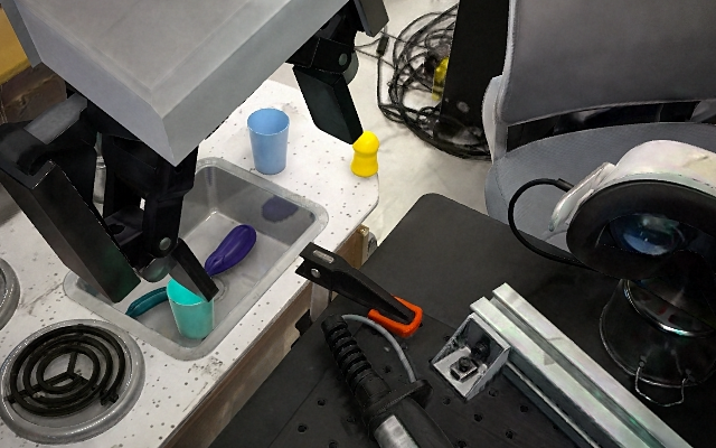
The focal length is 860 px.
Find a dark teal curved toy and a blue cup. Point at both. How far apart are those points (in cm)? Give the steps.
Dark teal curved toy: pixel (160, 297), depth ≈ 95.0 cm
Blue cup: pixel (258, 122), depth ≈ 100.5 cm
Offset across the image ≈ 22.3 cm
Depth offset = 100.5 − 95.0 = 5.5 cm
Total distance = √(offset across the image² + depth offset²) = √(22.3² + 5.5²) = 23.0 cm
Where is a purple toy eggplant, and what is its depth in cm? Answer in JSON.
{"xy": [232, 245], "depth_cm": 98.7}
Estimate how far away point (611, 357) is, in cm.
67.3
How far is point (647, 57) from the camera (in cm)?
119.5
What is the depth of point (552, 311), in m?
0.706
